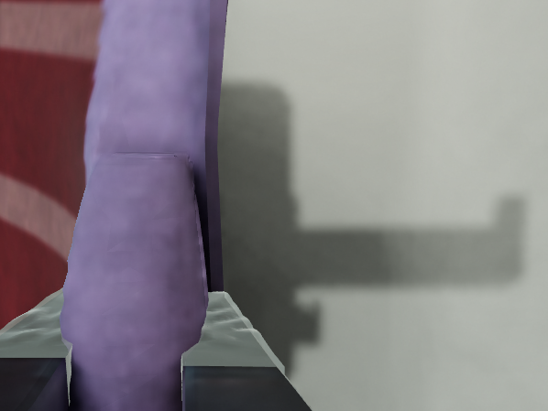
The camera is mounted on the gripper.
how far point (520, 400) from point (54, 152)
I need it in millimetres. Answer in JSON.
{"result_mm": 118}

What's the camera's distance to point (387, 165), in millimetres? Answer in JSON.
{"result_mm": 162}

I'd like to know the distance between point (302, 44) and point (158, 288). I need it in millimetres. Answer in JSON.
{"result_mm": 97}

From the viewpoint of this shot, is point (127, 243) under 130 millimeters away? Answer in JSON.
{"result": true}

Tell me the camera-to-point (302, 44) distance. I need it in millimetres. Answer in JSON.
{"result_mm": 155}

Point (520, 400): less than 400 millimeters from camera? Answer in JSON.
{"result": true}

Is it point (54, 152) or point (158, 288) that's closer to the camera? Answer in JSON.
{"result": "point (158, 288)"}

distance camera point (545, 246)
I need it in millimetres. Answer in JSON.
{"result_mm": 167}

